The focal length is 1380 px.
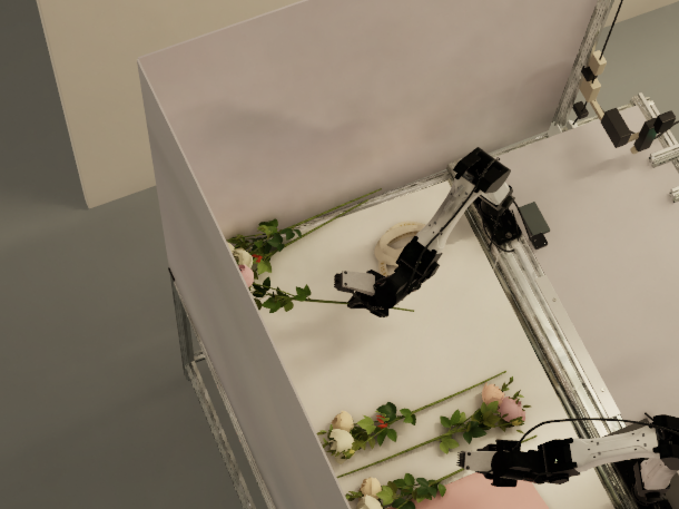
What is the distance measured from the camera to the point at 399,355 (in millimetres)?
3360

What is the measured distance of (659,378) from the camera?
336.1 cm

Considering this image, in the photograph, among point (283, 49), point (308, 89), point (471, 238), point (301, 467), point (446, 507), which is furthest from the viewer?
point (471, 238)

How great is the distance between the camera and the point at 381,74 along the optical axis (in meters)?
3.06

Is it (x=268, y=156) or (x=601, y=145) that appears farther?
(x=601, y=145)

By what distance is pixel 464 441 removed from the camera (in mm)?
3276

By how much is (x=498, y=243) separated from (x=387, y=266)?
0.28 m

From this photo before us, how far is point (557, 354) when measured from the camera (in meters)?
3.37

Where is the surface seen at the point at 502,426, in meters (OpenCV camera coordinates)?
(0.385, 0.405, 3.267)

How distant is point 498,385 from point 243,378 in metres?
0.73

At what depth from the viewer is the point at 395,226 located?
3504 mm

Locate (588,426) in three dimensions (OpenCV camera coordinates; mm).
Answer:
(593, 408, 3302)

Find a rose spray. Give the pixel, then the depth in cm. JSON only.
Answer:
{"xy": [248, 276], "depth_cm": 320.6}

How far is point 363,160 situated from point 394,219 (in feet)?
0.66

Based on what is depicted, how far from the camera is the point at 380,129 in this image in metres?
3.29

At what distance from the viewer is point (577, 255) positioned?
349.1cm

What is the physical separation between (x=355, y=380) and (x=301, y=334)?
17.6 cm

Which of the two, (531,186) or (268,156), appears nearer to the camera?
(268,156)
